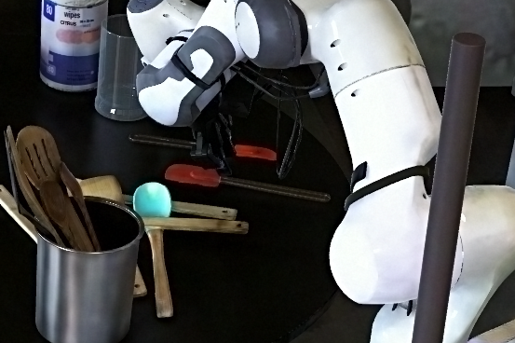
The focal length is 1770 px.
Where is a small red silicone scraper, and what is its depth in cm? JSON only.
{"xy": [140, 139], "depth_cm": 284.4}
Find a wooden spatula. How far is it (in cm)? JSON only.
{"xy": [168, 223], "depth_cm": 260.7}
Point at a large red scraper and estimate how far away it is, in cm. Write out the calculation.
Position in the image: (179, 172)
Edge pixels: (166, 170), (330, 197)
Span in the image = sqrt((330 - 166)**2 + (197 - 170)**2) = 166 px
Real span ~ 26.0 cm
Depth = focal length * real span / span in the image = 1770 * 26.0 / 166 = 277.2 cm
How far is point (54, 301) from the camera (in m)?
2.322
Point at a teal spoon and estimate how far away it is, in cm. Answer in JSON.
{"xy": [167, 303], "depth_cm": 245.3}
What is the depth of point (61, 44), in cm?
291.7
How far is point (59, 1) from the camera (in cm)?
287.8
